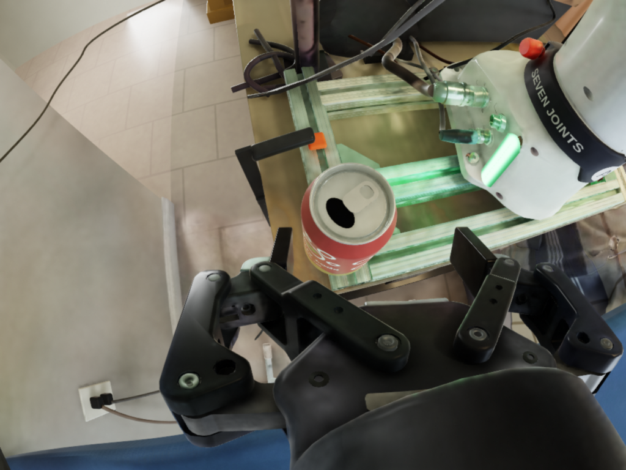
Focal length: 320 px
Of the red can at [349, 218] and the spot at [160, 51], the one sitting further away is the spot at [160, 51].
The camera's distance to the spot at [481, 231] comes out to 320 mm.
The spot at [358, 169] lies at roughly 201 mm from the camera.
